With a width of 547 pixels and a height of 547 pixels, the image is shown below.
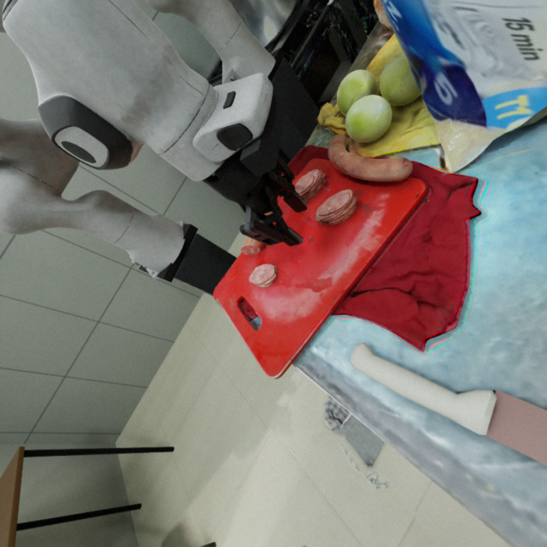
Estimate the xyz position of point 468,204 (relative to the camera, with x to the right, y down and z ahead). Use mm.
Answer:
(233, -83, 327)

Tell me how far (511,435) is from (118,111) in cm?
42.5

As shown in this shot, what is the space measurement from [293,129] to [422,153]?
70.1cm

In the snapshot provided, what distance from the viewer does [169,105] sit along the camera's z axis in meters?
0.238

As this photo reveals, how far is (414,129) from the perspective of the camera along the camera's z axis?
16.66 inches

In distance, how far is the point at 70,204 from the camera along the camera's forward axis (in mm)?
594

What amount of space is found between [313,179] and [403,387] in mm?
353

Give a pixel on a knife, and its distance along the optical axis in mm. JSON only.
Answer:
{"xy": [497, 417], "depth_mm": 234}

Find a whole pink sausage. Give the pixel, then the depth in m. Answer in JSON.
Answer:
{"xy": [346, 163], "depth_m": 0.432}

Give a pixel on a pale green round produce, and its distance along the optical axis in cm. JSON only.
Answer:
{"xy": [362, 126], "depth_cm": 43.7}

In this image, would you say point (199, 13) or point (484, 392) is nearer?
point (484, 392)

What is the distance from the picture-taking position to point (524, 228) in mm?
285

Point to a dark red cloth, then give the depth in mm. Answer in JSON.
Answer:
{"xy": [407, 291], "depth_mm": 329}

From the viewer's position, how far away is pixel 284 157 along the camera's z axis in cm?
191.2

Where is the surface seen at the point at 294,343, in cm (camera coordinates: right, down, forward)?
(3.0, 10.1, 39.3)

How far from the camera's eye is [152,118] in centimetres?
24.2

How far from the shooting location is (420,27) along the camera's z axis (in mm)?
296

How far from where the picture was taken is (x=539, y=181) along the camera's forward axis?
29.4 cm

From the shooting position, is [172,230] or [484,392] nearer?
[484,392]

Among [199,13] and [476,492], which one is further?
[199,13]

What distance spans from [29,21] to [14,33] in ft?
0.069
